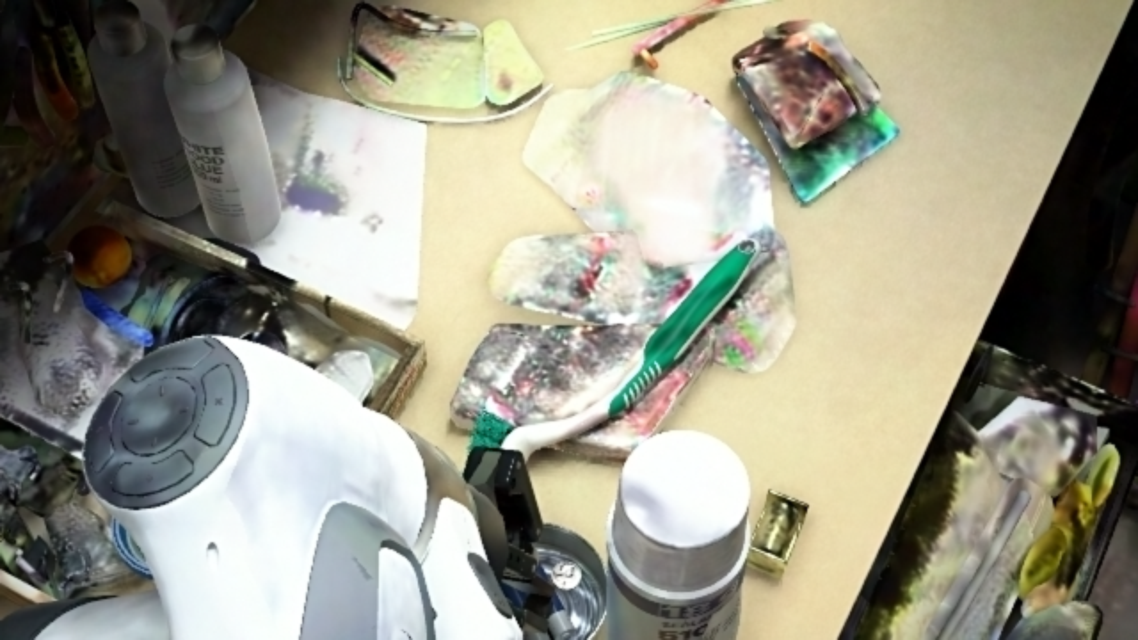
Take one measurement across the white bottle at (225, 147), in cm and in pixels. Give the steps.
Real size ≈ 5.1 cm
Endpoints: (188, 160), (264, 135)
Size in the image = √((264 − 188)² + (160 − 135)²) = 80 px
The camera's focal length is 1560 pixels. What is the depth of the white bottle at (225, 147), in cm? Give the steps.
Distance = focal length × real size / size in the image = 1560 × 5.1 / 80 = 99.4 cm
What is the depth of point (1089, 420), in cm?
115.5
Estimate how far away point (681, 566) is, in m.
0.70
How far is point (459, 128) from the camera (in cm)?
112.5
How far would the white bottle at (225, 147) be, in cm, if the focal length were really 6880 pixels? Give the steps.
Distance = focal length × real size / size in the image = 6880 × 5.1 / 80 = 438.6 cm
